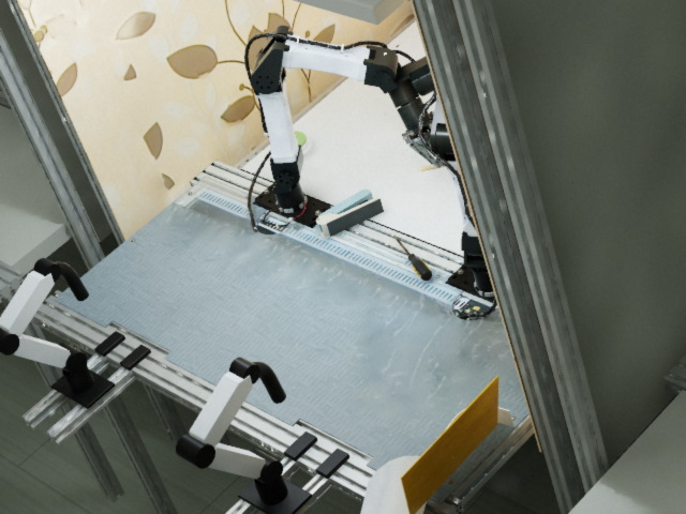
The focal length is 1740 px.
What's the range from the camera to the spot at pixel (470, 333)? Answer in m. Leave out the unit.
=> 3.50
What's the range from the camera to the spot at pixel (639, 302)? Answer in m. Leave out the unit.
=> 3.13
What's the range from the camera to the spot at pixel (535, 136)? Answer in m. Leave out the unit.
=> 2.77
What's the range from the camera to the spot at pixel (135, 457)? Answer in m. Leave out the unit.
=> 4.24
